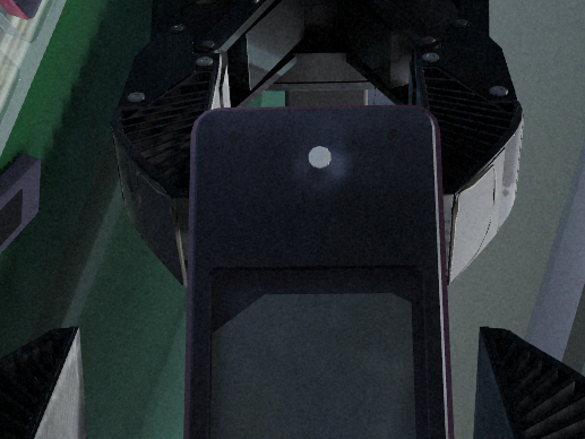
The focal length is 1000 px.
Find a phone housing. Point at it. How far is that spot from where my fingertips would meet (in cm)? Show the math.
Where the fingertips would meet: at (310, 351), depth: about 19.9 cm
Phone housing: at (293, 303), depth: about 20.8 cm
Forward = object depth - fingertip depth = 20.8 - 19.9 = 0.9 cm
Right of the fingertips: about -0.3 cm
Down from the fingertips: about -0.8 cm
Straight-line distance = sqrt(forward^2 + right^2 + down^2) = sqrt(0.9^2 + (-0.3)^2 + (-0.8)^2) = 1.2 cm
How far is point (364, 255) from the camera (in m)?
0.207
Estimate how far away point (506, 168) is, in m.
0.238
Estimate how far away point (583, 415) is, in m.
0.160
